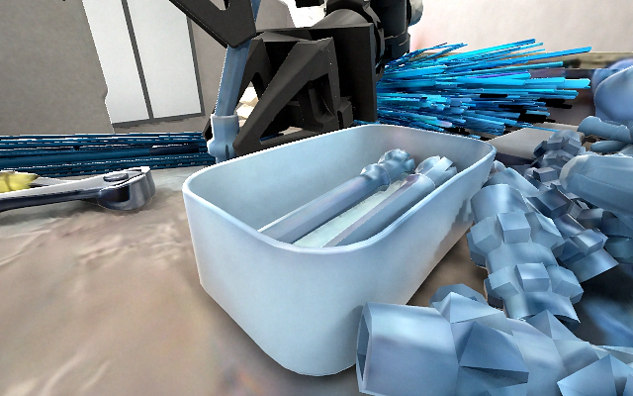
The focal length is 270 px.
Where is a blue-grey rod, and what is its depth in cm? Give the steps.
Position in the image: (234, 58)
Edges: (222, 115), (238, 46)
Apparent span = sqrt((238 - 222)^2 + (115 - 46)^2) = 71 px
Actual span ≈ 3.5 cm
Depth = focal length * actual span / apparent span = 270 * 3.5 / 71 = 13.3 cm
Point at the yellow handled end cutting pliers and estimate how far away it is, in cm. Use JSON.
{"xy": [136, 184], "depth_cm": 13.4}
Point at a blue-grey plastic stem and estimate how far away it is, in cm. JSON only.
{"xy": [311, 218], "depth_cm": 9.2}
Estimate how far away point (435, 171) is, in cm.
11.9
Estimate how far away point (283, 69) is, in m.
0.16
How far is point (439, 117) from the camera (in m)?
0.27
